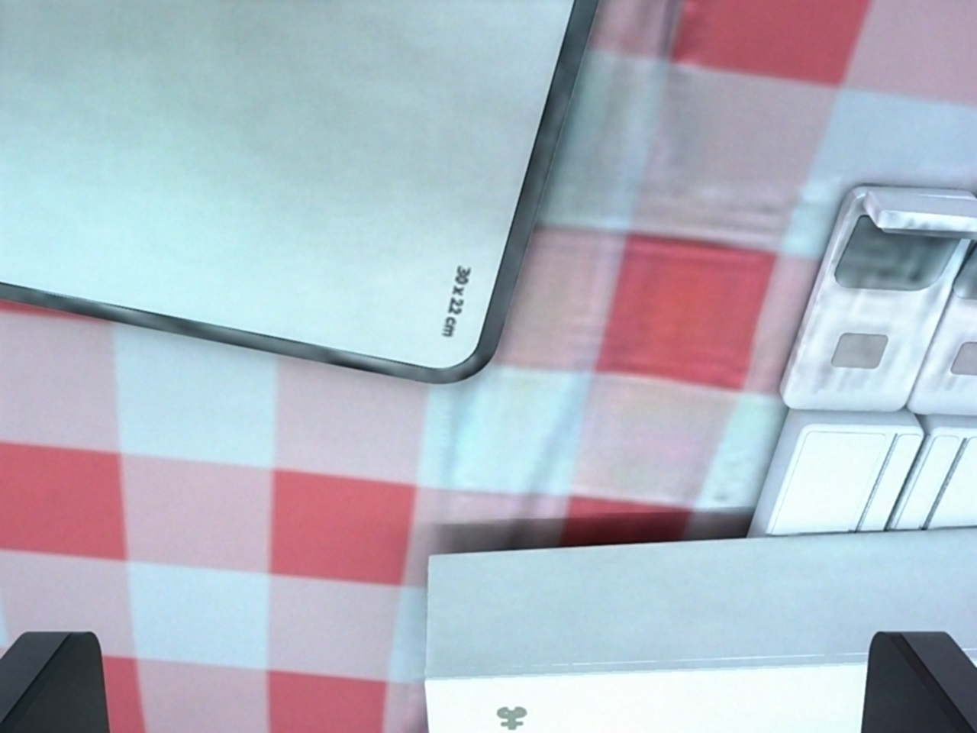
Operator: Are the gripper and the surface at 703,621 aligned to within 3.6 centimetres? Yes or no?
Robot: No.
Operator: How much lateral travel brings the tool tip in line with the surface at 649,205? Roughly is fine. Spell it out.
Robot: Four centimetres to the right.
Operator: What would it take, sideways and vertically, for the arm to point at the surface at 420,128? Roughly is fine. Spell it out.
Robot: One centimetre to the left, six centimetres up.
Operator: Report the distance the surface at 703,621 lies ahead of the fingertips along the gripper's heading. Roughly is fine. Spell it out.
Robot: Thirteen centimetres.
